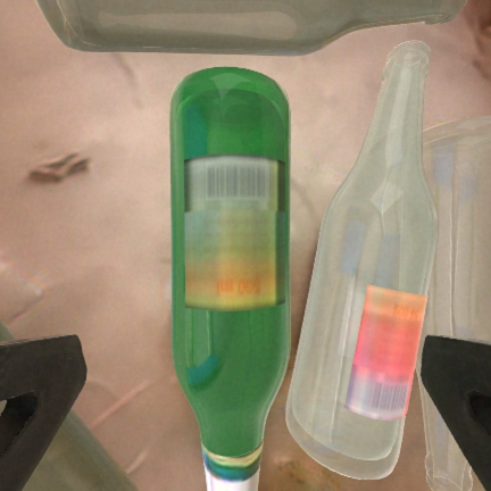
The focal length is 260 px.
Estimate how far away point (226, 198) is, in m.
0.120
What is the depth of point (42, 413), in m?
0.054
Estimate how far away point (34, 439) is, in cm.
5.2
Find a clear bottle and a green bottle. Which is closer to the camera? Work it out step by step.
Clear bottle: pixel (393, 255), depth ≈ 14.3 cm
Green bottle: pixel (209, 121), depth ≈ 12.0 cm
Comparison: 12.0 < 14.3
Answer: green bottle
